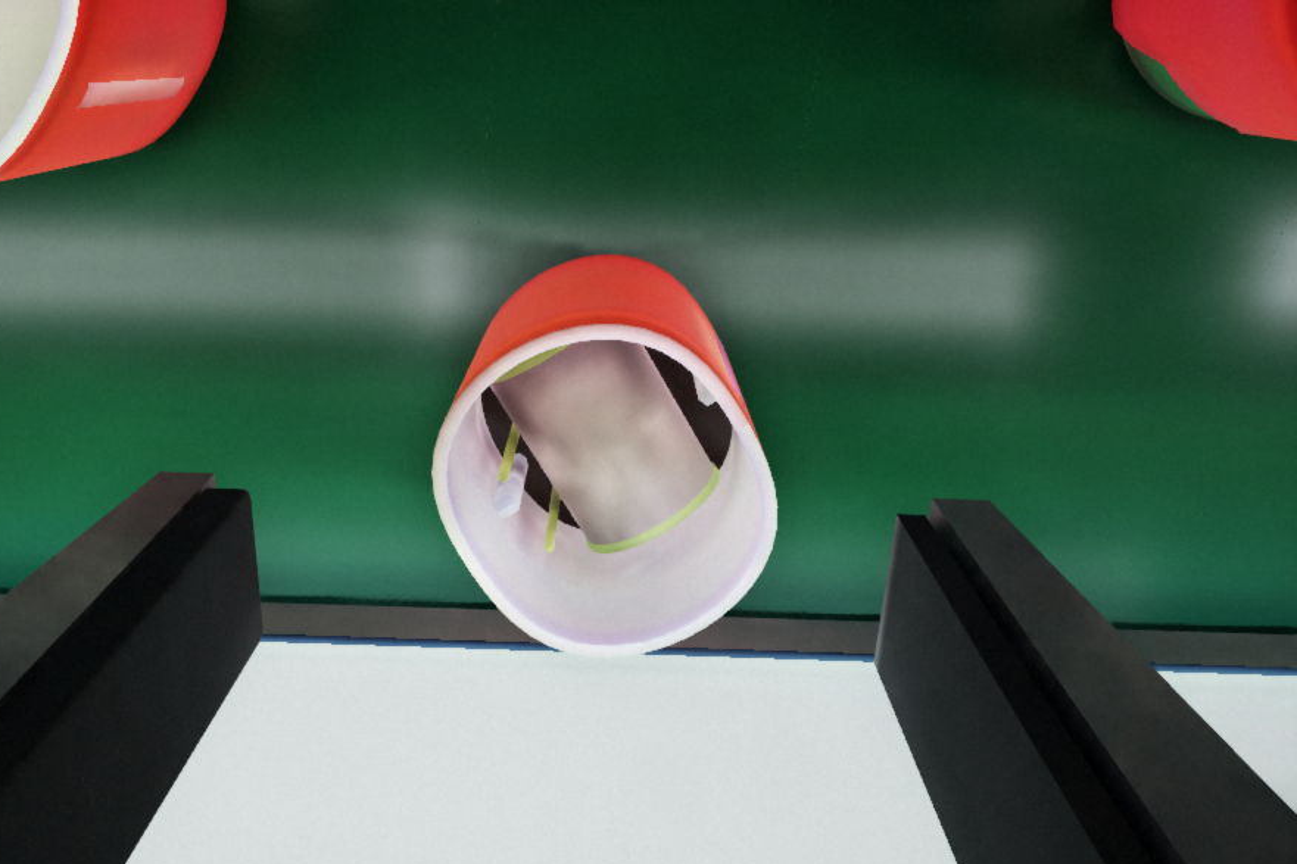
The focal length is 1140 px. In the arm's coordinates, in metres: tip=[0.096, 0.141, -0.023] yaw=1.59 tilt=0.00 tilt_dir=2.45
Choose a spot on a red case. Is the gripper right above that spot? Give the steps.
Red case: at (589, 507)
Where the gripper would land: (577, 446)
Offset right in the image: about 0.002 m
Offset up in the image: about -0.007 m
Image right, in the arm's axes = (cos(yaw), sin(yaw)) = (cos(1.59), sin(1.59)) = (-0.019, 1.000)
Image up, in the arm's axes = (-sin(yaw), cos(yaw)) = (-1.000, -0.019)
Move = offset right * image right + offset up * image up = 0.002 * (-0.019, 1.000) + (-0.007) * (-1.000, -0.019) = (0.007, 0.002) m
Goal = tip + move = (0.096, 0.141) + (0.007, 0.002) = (0.103, 0.143) m
Distance to move = sqrt(0.007^2 + 0.002^2) = 0.007 m
Lined up (within 0.02 m)? 0.007 < 0.02, so yes
